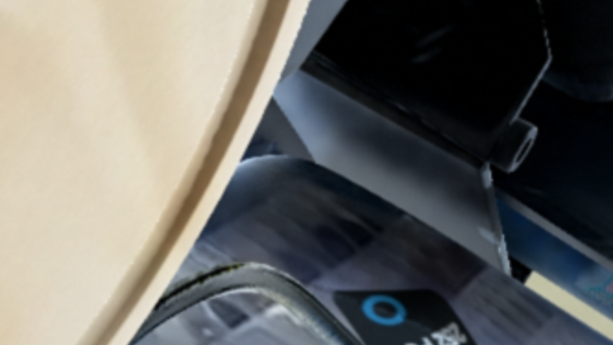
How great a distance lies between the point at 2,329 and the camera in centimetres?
21.8

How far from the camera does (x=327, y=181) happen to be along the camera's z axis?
2.310 ft

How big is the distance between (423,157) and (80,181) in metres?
0.42

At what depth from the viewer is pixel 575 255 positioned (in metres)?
0.80

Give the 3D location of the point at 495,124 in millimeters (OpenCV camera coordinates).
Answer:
(77, -20, 577)

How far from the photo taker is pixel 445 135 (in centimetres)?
58.3

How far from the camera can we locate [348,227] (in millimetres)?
667

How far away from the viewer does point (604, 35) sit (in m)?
0.59

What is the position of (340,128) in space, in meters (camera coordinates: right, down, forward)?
(0.016, -0.021, 0.678)

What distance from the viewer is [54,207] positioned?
0.21m

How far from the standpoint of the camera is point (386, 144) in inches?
25.49

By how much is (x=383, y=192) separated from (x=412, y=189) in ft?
0.22

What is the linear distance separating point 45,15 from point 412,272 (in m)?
0.48

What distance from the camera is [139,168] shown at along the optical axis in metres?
0.23

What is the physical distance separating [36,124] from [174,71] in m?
0.04

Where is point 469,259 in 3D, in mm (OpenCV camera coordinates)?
(79, 42, 687)
